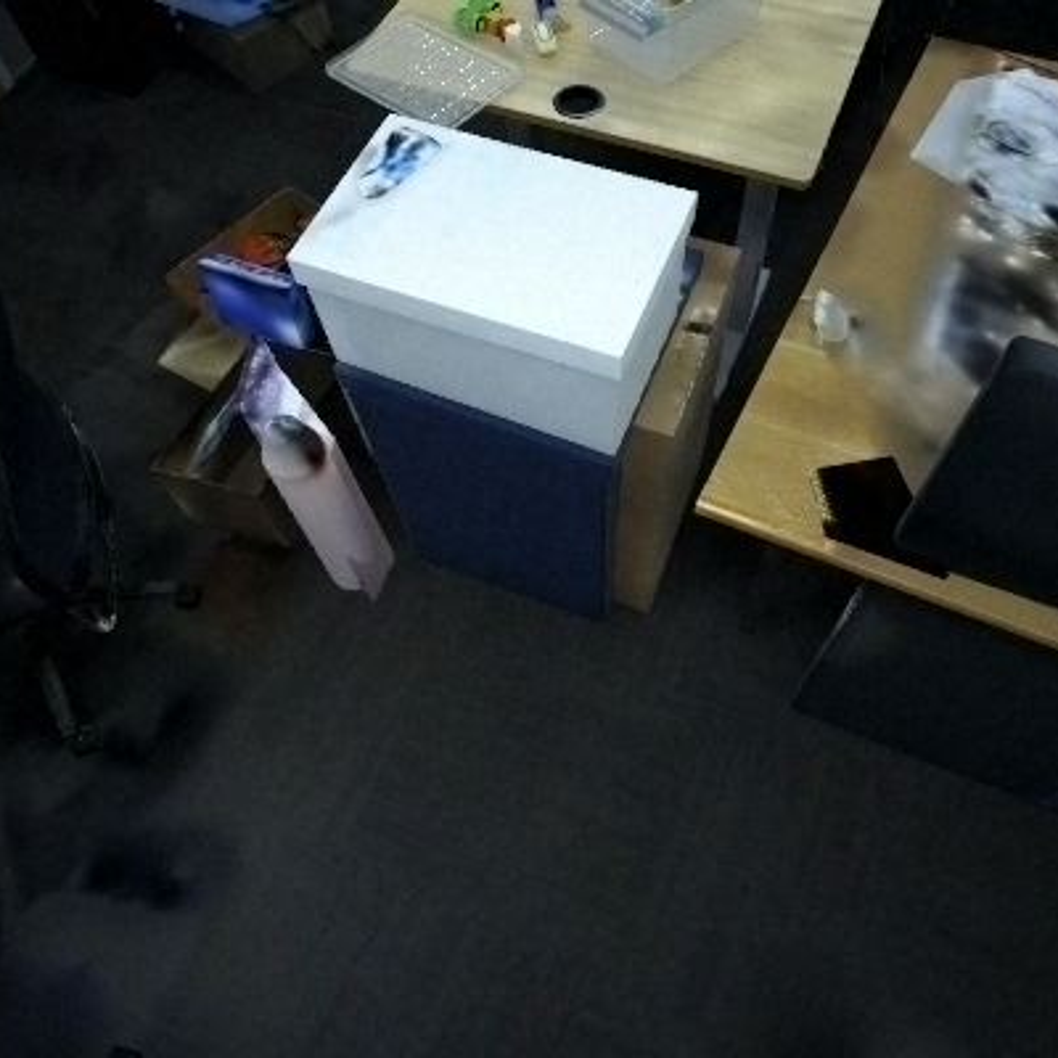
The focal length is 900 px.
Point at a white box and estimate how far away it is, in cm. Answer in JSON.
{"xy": [588, 242], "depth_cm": 127.0}
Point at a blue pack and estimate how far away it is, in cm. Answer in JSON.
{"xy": [265, 297], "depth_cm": 160.5}
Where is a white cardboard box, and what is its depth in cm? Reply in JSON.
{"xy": [395, 350], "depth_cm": 138.8}
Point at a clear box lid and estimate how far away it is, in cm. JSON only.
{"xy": [429, 72], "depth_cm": 168.9}
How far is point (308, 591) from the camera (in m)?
2.13
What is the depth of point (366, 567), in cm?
204.2
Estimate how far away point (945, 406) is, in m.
1.42
